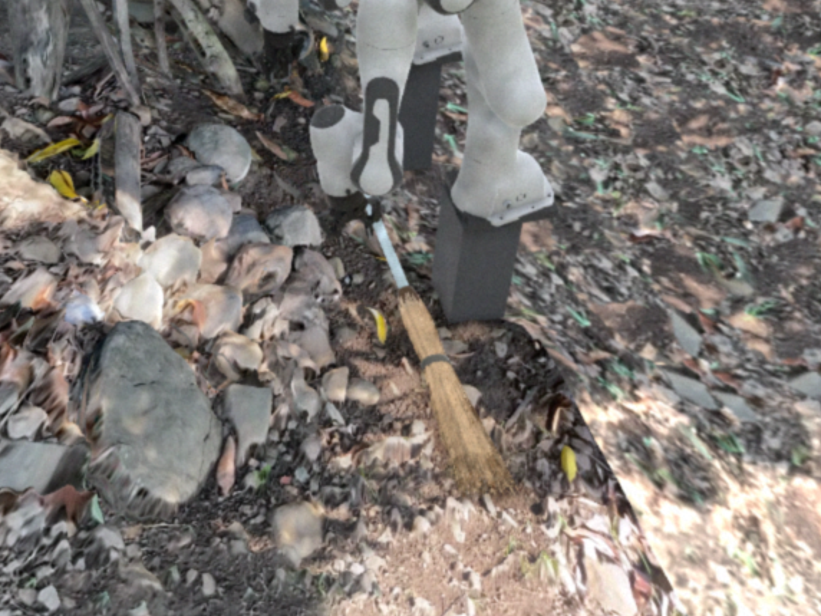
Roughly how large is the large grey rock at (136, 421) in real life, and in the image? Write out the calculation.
Actual span ≈ 30.2 cm
Endpoints: (89, 374), (201, 486)
Apparent span = sqrt((201 - 89)^2 + (486 - 374)^2) = 158 px
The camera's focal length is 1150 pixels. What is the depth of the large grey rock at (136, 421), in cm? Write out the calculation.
Distance from the camera = focal length * actual span / apparent span = 1150 * 30.2 / 158 = 219.8 cm
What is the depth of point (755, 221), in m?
3.32
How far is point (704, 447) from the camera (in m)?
2.68
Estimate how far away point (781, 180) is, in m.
3.46
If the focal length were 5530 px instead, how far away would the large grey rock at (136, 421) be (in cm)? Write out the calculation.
Distance from the camera = focal length * actual span / apparent span = 5530 * 30.2 / 158 = 1057.0 cm
